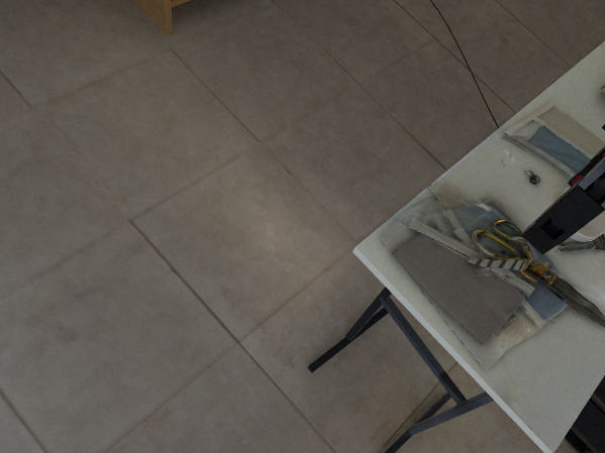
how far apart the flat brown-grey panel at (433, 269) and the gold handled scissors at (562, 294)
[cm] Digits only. 21.2
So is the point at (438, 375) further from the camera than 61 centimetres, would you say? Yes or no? yes
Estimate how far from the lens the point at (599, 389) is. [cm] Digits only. 111.4
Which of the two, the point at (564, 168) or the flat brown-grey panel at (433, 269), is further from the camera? point at (564, 168)
